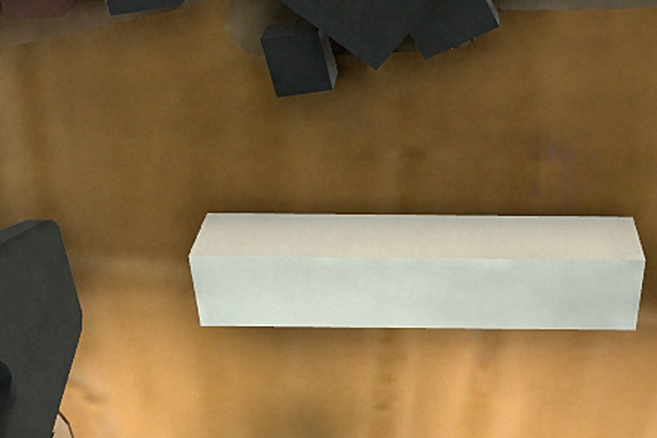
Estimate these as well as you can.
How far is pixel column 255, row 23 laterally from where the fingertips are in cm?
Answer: Left: 1.3 centimetres
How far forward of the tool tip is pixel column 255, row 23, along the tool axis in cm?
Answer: 0.9 centimetres
